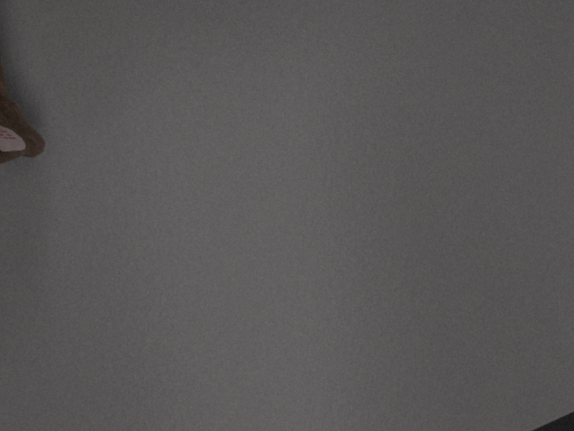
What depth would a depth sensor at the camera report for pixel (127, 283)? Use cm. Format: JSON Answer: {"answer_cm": 30.5}
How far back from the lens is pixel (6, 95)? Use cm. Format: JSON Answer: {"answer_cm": 26.2}
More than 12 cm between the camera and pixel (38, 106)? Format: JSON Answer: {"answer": true}
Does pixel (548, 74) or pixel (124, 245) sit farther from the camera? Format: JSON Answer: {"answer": "pixel (548, 74)"}
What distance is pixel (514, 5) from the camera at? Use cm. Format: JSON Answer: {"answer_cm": 42.0}
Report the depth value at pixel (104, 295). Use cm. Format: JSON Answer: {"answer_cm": 29.9}
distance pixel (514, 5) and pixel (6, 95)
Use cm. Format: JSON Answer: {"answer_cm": 24.5}
